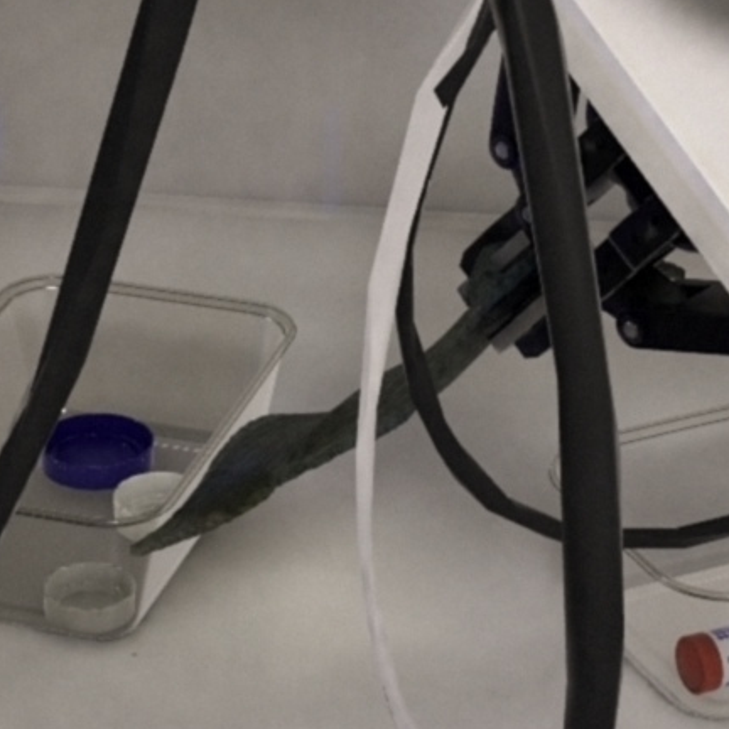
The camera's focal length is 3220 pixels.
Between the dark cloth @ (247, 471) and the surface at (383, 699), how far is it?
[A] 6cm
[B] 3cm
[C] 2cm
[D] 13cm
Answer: [D] 13cm
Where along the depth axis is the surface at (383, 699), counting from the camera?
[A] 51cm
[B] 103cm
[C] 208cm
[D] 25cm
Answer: [B] 103cm
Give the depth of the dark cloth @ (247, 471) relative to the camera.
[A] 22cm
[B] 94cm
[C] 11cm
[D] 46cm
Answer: [B] 94cm
